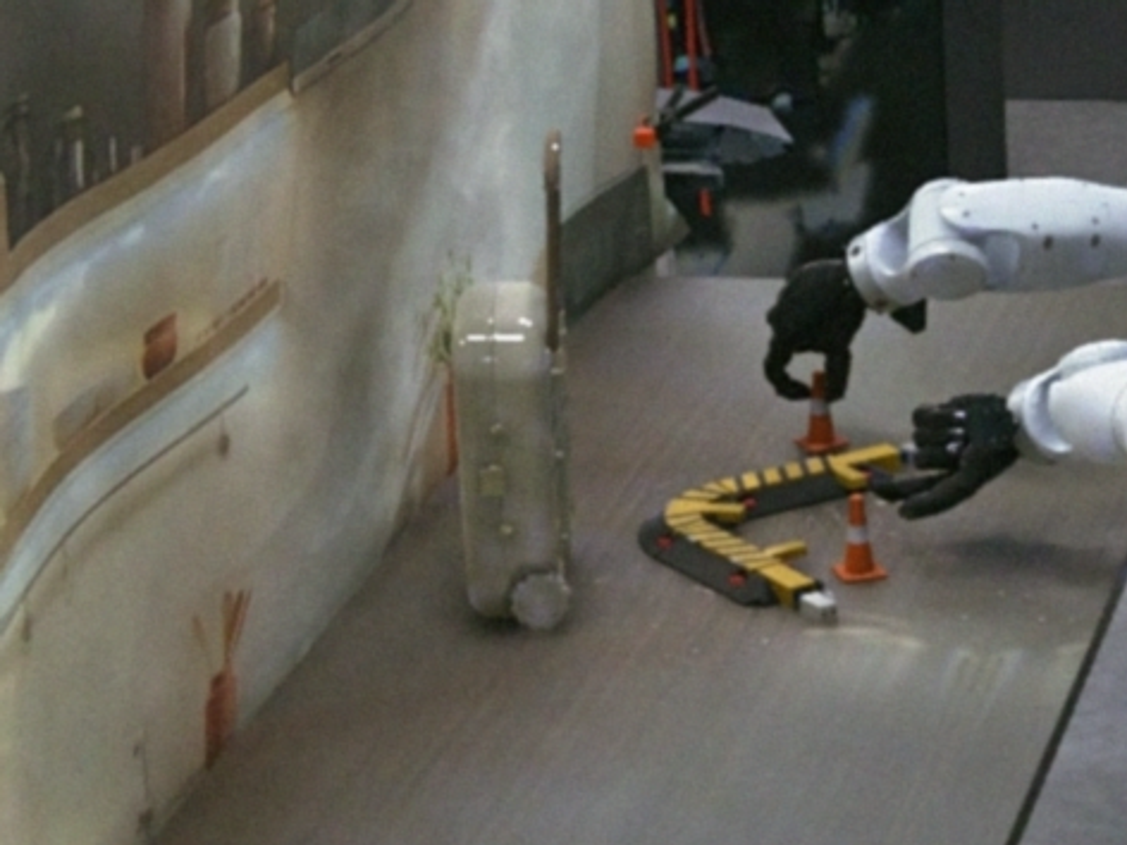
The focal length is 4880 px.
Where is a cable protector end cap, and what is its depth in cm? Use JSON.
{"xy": [786, 578], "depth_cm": 444.7}
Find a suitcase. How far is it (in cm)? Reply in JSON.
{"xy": [512, 347], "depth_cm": 433.3}
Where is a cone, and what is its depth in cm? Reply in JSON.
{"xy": [822, 430], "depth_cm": 481.6}
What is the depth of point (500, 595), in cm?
439.9
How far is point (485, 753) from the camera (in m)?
4.149
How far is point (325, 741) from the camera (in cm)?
419.0
